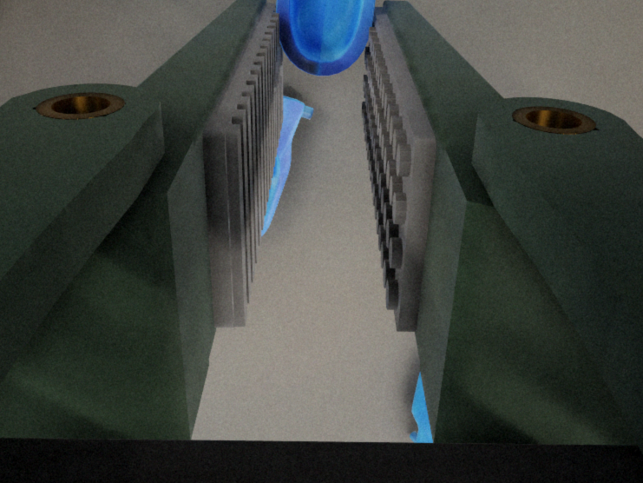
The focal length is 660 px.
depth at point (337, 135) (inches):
7.0
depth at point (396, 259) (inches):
2.6
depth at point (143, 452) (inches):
1.0
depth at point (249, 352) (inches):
8.3
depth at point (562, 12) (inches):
6.8
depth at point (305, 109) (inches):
6.5
